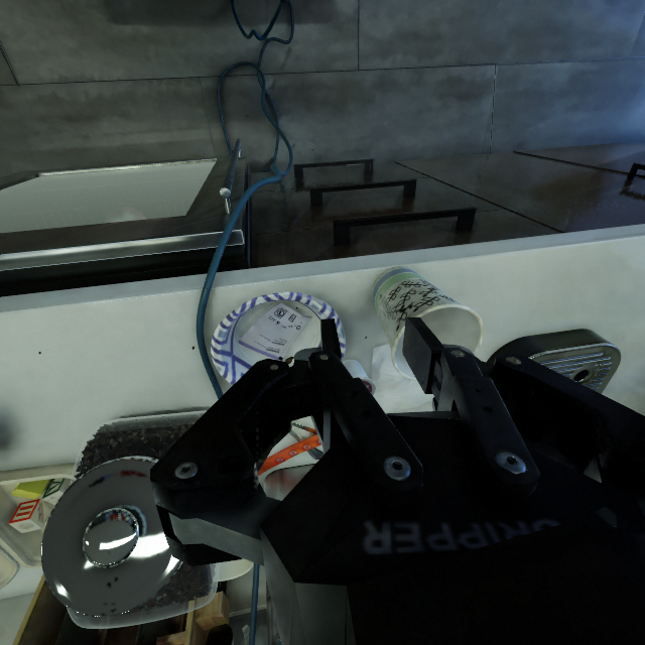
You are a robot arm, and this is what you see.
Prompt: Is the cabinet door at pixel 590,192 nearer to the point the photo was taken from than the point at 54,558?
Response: No

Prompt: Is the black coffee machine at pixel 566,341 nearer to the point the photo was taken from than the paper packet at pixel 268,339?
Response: No

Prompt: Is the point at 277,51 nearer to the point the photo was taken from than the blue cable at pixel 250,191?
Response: No

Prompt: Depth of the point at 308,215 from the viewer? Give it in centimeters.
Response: 61.4 cm

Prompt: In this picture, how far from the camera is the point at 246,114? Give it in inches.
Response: 39.4 in

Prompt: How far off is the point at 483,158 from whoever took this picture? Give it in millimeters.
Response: 1023 mm

